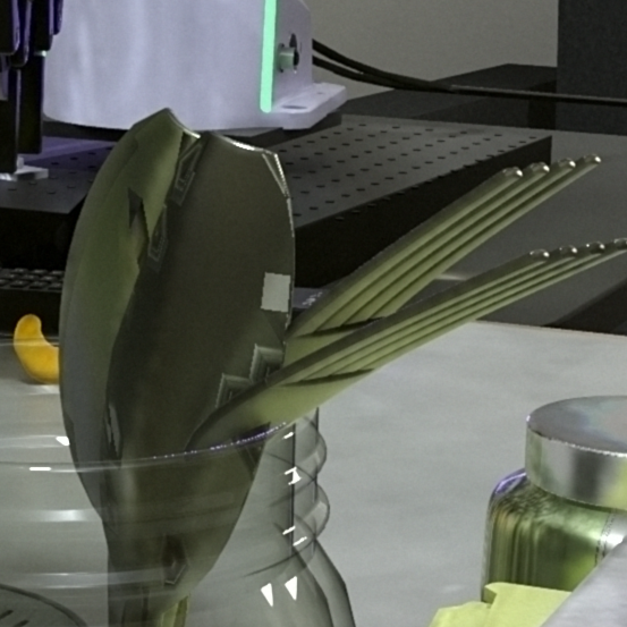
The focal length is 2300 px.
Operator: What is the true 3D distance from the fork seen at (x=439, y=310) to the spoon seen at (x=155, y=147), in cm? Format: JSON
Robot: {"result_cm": 4.7}
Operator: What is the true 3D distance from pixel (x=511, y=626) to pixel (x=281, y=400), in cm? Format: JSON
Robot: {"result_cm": 24.9}
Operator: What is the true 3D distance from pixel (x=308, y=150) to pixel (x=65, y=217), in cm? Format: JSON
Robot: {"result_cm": 29.0}
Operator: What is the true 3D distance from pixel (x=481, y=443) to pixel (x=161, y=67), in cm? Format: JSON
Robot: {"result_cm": 57.3}
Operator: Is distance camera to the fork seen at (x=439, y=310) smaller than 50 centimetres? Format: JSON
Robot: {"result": true}
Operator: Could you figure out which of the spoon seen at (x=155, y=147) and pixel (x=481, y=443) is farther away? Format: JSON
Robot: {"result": "pixel (x=481, y=443)"}
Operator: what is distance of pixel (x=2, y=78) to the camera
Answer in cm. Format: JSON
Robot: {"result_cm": 79.6}
